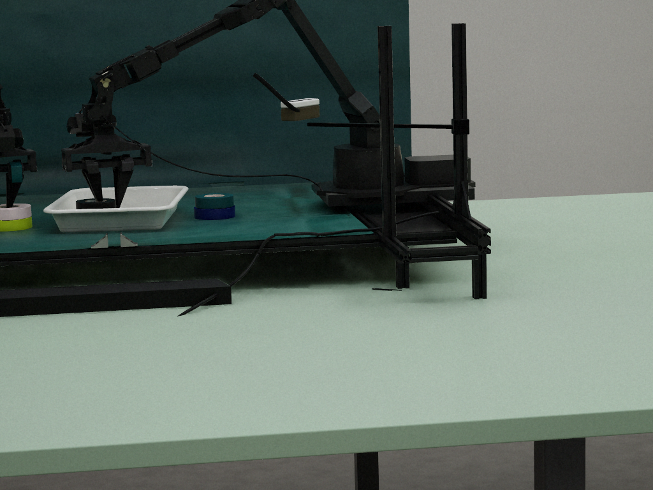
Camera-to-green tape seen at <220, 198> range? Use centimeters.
Maybe 261 cm.

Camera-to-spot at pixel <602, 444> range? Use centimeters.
Maybe 395 cm.

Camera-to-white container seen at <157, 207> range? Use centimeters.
Maybe 248 cm.

